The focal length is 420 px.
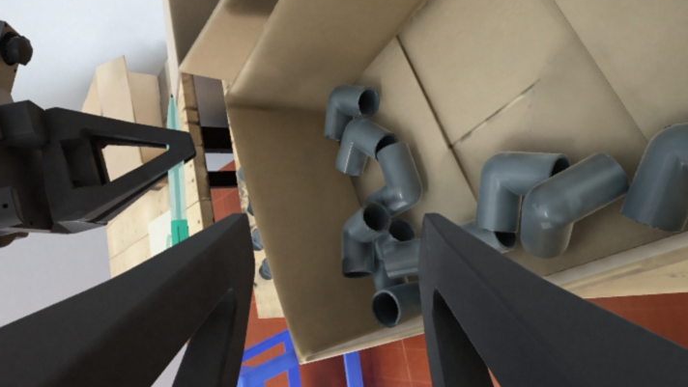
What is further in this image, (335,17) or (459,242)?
(335,17)

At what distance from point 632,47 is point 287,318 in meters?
0.26

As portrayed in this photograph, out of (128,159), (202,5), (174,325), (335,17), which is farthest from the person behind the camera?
(128,159)

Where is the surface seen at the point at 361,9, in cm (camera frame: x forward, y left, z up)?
(29.6, -1.3, 13.1)

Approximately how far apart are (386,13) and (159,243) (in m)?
0.76

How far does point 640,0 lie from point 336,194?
0.24m

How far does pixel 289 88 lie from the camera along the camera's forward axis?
1.164 ft

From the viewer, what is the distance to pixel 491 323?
0.04 metres

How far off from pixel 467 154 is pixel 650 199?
0.12 metres

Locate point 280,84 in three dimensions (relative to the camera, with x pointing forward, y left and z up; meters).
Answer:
(0.347, 0.052, 0.090)

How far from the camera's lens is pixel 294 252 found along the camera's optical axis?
0.31m

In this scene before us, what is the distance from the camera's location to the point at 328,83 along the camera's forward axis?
1.193ft

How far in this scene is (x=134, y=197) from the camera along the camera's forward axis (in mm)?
279

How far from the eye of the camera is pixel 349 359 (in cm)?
117.5

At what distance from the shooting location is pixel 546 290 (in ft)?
0.14

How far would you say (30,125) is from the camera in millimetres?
224

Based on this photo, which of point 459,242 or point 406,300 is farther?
point 406,300
